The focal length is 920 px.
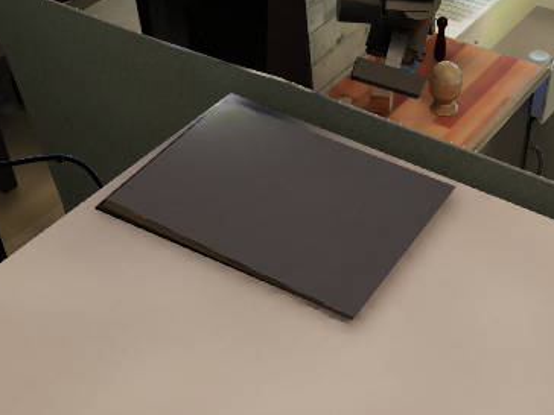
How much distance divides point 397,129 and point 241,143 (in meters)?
0.173

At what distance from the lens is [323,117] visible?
1.081 meters

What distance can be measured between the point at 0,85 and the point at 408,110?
145.5 centimetres

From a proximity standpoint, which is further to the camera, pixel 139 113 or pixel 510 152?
pixel 510 152

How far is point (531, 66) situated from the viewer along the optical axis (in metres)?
1.430

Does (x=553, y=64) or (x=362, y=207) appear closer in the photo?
(x=362, y=207)

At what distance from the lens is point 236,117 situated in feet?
3.448

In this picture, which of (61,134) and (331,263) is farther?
(61,134)

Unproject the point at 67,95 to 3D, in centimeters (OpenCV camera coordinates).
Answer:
(-32.2, -17.3, 143.1)

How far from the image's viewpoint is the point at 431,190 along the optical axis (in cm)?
93.6

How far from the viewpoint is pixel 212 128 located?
3.403 feet

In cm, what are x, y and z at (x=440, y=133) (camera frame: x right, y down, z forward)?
(23.2, -10.6, 130.9)

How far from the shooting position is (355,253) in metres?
0.872

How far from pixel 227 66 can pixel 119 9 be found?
172.2 cm

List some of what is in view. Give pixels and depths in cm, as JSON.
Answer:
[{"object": "pale wooden egg cup", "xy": [448, 98], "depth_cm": 131.2}, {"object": "laptop", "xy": [239, 160], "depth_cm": 99.0}]

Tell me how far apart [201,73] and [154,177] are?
24.5 cm

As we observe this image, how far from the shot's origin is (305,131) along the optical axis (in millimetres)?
1025

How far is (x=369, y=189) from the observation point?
0.943 m
